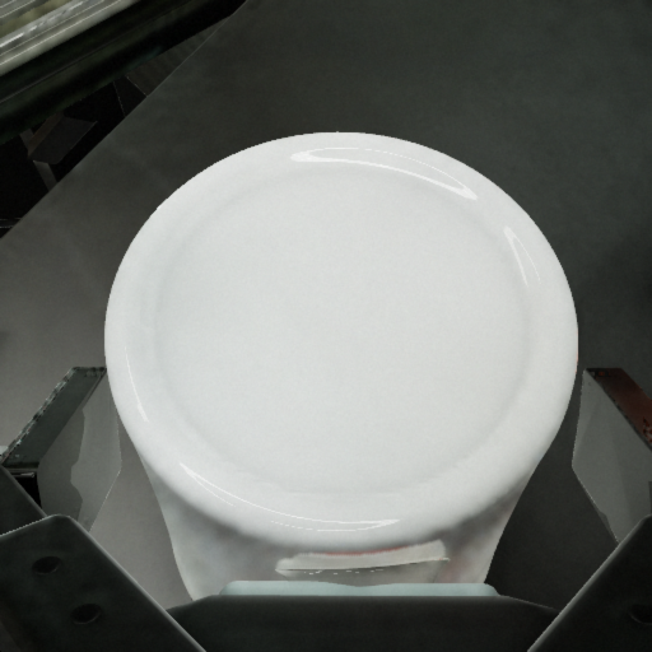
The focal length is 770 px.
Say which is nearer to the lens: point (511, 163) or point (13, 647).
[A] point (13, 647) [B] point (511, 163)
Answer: [A] point (13, 647)
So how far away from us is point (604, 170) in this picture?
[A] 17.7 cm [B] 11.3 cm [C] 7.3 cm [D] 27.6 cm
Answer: [D] 27.6 cm
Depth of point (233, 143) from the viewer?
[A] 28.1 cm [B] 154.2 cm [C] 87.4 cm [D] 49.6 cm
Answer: [A] 28.1 cm
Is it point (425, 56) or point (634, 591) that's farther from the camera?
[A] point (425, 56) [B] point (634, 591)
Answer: [A] point (425, 56)
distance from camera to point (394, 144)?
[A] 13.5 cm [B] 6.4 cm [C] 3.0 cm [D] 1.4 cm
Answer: [A] 13.5 cm
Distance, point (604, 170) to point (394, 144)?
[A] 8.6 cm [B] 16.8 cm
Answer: [B] 16.8 cm
